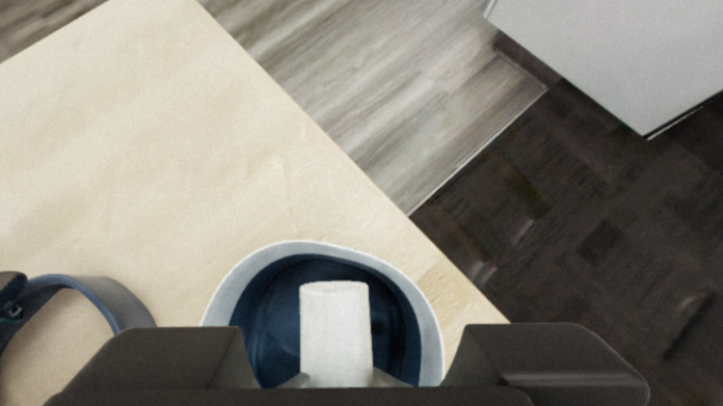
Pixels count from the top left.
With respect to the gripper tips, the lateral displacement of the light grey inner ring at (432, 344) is 53 millimeters right.
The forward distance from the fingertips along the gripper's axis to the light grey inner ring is 23 millimeters.
